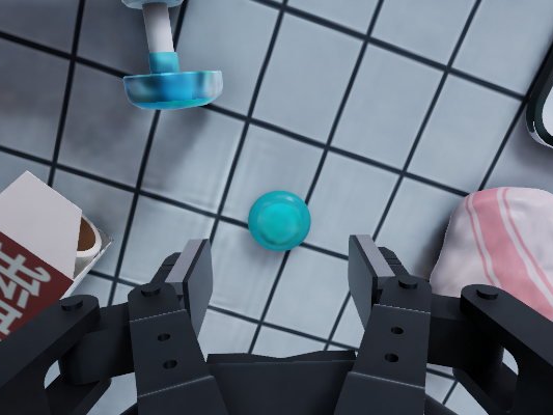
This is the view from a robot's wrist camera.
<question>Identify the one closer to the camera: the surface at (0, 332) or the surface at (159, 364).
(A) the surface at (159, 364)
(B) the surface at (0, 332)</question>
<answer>(A)</answer>
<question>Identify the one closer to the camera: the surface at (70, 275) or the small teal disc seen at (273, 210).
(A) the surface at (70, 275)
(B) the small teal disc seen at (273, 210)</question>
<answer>(A)</answer>
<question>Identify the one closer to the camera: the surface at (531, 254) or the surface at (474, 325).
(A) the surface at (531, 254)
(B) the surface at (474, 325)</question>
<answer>(B)</answer>
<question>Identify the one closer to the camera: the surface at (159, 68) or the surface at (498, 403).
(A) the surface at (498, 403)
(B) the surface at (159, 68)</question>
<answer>(A)</answer>
